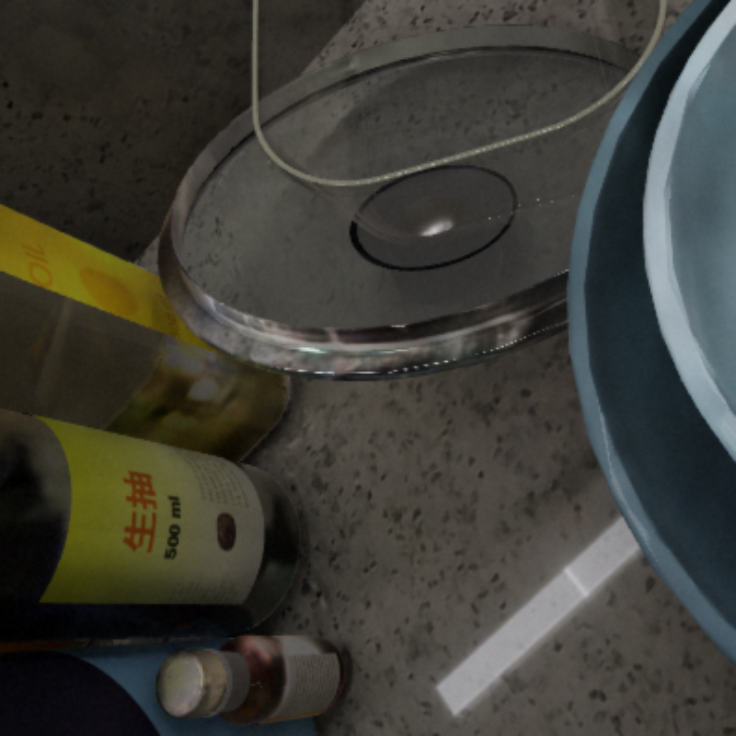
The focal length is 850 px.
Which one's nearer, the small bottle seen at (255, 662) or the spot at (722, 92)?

spot at (722, 92)

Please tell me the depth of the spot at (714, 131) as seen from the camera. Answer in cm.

19.6

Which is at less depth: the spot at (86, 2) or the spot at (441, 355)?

spot at (441, 355)

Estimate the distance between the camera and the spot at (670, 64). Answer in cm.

20.8

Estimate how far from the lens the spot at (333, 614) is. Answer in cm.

33.0

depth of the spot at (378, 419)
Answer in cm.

34.0

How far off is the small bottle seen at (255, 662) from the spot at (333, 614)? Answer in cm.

5.4

